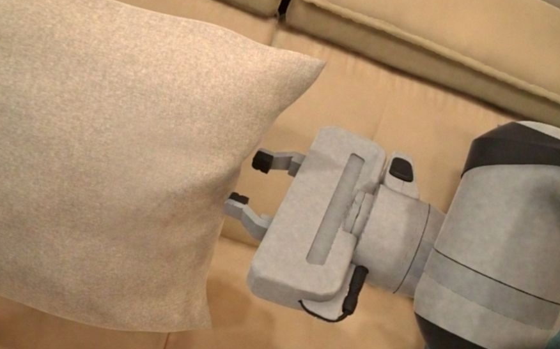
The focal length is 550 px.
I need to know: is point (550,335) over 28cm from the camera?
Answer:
Yes.
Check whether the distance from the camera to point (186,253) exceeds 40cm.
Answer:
Yes.
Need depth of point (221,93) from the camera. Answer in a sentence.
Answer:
The camera's distance to point (221,93) comes out to 42.7cm.
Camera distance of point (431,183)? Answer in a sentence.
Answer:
From the lens, point (431,183) is about 88.8cm away.
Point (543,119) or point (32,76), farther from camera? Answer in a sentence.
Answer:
Out of point (543,119) and point (32,76), the one further from the camera is point (543,119).
